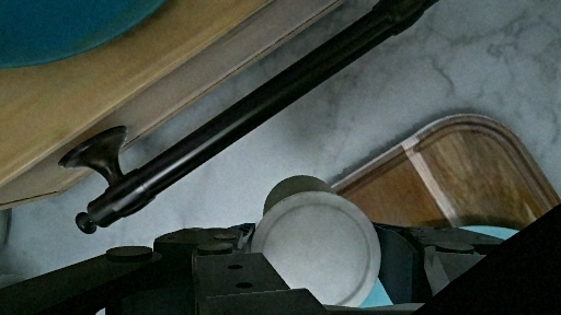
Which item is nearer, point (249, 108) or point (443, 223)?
point (249, 108)

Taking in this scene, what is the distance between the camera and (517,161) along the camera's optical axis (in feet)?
1.16

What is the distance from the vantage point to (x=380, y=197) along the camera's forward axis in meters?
0.36

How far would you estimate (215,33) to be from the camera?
0.23 meters

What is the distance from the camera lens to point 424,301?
0.10 m

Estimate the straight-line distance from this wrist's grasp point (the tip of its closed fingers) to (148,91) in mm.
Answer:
143

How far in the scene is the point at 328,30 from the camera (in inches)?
14.54

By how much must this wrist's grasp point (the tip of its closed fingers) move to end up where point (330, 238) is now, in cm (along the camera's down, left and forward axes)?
(-0.6, -0.5, -3.5)

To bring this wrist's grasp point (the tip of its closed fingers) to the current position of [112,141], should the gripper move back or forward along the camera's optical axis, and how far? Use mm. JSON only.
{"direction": "forward", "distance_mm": 109}

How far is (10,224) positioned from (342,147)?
0.31 meters

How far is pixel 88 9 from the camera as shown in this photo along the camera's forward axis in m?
0.23

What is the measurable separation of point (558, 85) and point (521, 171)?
0.09m

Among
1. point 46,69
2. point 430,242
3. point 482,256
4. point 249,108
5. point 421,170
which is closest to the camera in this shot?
point 482,256

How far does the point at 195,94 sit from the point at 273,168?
0.10 meters

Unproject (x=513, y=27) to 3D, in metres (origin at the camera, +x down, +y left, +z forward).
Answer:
(-0.116, -0.207, 0.369)

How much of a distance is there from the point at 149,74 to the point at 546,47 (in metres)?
0.34

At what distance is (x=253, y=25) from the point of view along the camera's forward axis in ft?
0.86

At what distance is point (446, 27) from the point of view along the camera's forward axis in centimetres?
36.9

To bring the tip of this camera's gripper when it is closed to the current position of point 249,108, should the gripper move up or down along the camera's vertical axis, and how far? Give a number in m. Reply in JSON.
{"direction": "up", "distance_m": 0.064}

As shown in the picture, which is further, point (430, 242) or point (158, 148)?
point (158, 148)

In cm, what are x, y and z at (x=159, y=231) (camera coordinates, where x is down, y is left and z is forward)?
(6.7, 10.9, 37.4)

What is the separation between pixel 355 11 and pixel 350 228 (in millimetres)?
284

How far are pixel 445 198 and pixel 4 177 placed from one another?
32.3 cm

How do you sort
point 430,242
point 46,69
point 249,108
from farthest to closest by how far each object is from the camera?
1. point 249,108
2. point 46,69
3. point 430,242

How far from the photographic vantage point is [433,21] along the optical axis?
0.37 meters

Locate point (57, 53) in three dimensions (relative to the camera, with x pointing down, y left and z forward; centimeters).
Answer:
(-5.4, 11.4, 21.2)
